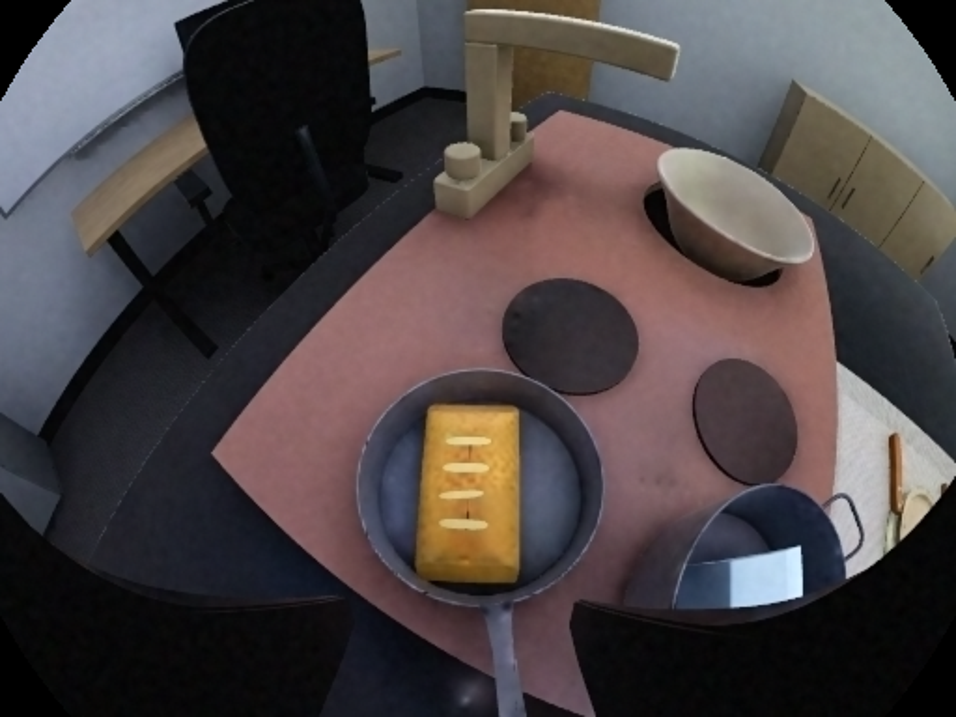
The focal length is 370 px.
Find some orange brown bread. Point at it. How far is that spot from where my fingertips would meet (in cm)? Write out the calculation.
Where the fingertips would meet: at (460, 617), depth ≈ 8.6 cm
Orange brown bread: at (471, 493), depth ≈ 16.3 cm
Ahead = object depth - fingertip depth = 16.3 - 8.6 = 7.7 cm
Right of the fingertips ≈ 0.2 cm
Down from the fingertips ≈ -0.9 cm
Total distance = sqrt(ahead^2 + right^2 + down^2) = sqrt(7.7^2 + 0.2^2 + (-0.9)^2) = 7.8 cm
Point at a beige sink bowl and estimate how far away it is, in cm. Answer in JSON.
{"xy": [721, 202], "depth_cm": 35.3}
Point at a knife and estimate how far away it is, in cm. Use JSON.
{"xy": [893, 441], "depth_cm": 21.6}
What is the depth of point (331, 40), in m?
0.601
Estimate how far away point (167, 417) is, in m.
1.135
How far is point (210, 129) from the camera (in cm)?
54.8
